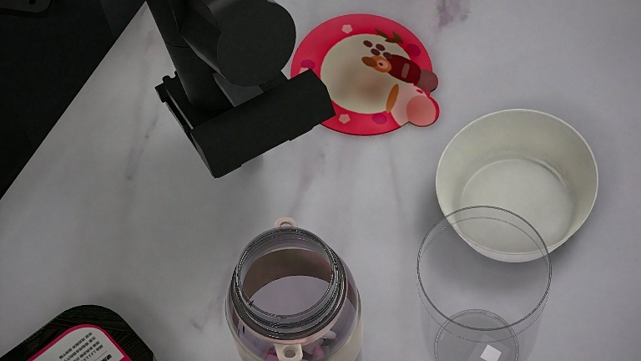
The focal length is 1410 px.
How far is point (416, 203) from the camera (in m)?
1.075
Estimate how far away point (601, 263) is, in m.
1.043
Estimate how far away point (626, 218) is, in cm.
105.8
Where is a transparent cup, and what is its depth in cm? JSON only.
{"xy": [466, 309], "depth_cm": 103.0}
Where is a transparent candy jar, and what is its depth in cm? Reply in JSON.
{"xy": [275, 289], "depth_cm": 95.8}
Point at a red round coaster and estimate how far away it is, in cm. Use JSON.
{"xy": [375, 52], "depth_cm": 113.5}
